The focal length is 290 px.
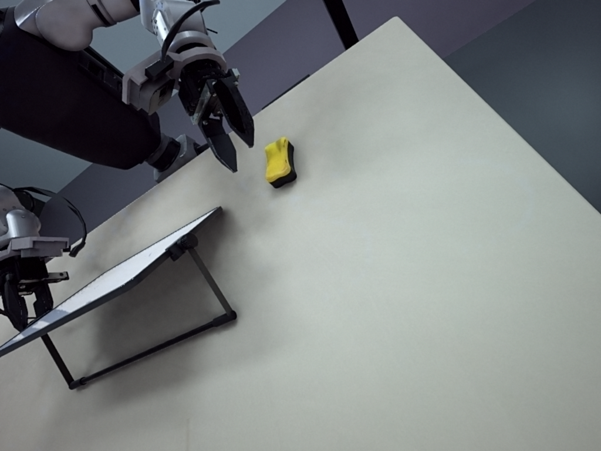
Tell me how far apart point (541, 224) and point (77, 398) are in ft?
1.973

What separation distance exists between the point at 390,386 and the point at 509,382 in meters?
0.079

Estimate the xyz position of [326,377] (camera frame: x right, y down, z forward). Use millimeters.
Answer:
(22, 132, 256)

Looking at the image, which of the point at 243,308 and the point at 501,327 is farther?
the point at 243,308

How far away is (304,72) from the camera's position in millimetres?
1969

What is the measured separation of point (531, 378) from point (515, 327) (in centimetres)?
3.1

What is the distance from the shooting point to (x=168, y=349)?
37.4 cm

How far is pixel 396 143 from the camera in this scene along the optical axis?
32.7cm

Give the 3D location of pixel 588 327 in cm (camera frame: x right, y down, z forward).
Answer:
(18.1, 6.4, 18.5)

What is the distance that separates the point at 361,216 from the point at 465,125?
13.5 centimetres

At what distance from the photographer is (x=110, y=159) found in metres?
0.655

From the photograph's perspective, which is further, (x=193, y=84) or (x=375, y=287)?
(x=193, y=84)

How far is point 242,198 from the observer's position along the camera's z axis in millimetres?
430

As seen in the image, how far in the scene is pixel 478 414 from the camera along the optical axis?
0.194 m

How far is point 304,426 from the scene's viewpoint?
24.8 cm

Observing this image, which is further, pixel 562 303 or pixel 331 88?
pixel 331 88

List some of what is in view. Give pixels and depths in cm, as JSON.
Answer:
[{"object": "whiteboard", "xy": [120, 279], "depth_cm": 32.0}]

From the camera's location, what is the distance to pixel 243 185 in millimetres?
442
